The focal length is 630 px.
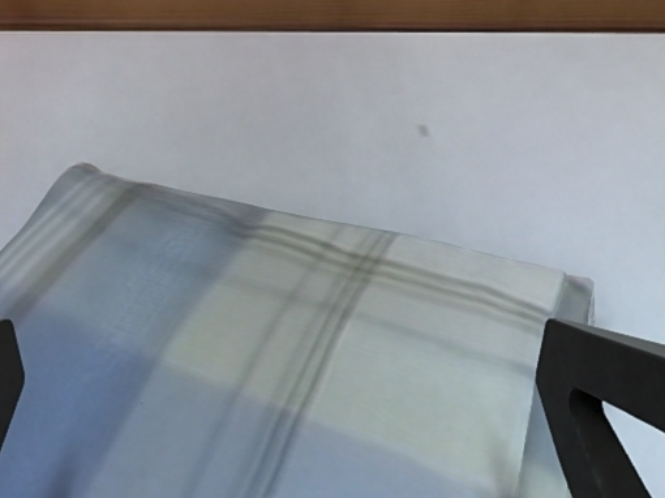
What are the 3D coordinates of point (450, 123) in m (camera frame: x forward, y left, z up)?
(0.316, -0.058, 0.062)

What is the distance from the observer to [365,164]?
291 millimetres

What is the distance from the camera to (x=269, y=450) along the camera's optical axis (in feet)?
0.503

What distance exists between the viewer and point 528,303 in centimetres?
18.8

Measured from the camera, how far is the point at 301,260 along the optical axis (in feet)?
0.650

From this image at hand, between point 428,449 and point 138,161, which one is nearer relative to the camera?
point 428,449

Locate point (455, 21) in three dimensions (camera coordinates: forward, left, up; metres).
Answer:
(0.378, -0.072, 0.133)

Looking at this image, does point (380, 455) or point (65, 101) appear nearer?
point (380, 455)

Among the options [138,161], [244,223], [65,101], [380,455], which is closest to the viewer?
[380,455]

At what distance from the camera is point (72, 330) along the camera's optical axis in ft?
0.578

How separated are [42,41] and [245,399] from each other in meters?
0.290

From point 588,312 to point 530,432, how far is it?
0.056 meters

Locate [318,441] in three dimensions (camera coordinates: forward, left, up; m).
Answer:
(0.155, 0.003, -0.048)

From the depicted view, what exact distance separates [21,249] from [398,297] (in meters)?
0.120

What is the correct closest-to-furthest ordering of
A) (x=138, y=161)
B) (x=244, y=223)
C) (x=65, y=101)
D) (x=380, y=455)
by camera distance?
(x=380, y=455) → (x=244, y=223) → (x=138, y=161) → (x=65, y=101)

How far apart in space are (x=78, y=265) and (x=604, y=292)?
0.623ft

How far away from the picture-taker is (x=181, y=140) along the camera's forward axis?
0.298 meters

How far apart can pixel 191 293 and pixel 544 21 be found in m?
0.295

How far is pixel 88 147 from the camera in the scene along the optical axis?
0.292 m

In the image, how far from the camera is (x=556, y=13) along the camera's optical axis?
37.8 centimetres

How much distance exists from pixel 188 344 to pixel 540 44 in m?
0.293

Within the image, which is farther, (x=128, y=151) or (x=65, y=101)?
(x=65, y=101)

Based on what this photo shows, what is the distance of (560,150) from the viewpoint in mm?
303
